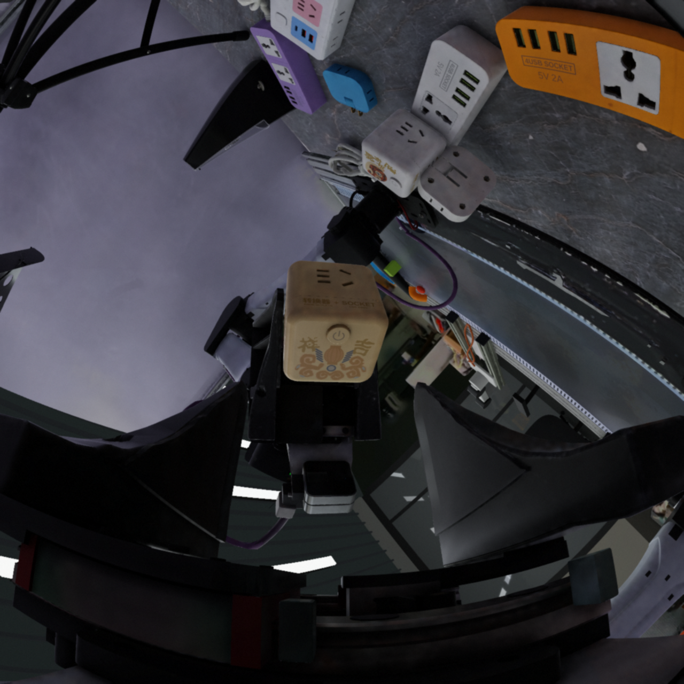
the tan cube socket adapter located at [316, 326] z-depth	17.8 centimetres
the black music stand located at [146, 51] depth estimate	23.2 centimetres
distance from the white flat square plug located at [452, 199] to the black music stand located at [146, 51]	38.0 centimetres
